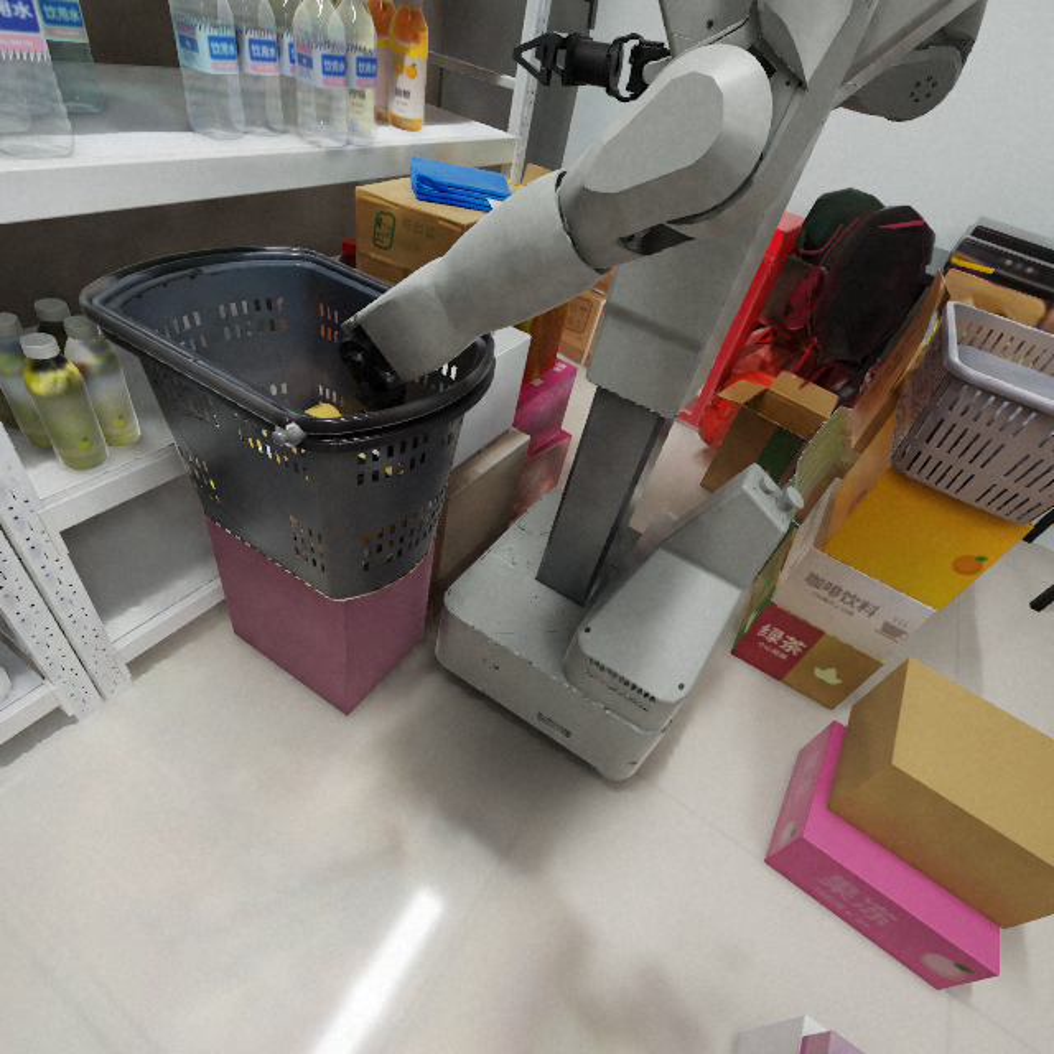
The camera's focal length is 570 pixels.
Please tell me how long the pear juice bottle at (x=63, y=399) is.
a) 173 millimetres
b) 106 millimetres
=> a
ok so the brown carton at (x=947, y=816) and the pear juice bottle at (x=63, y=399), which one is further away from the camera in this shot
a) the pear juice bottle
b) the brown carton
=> b
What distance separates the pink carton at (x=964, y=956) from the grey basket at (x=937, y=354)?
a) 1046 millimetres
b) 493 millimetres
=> a
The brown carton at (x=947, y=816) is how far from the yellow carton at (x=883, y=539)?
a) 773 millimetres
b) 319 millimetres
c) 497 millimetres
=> c
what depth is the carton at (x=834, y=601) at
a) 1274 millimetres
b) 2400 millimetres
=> a
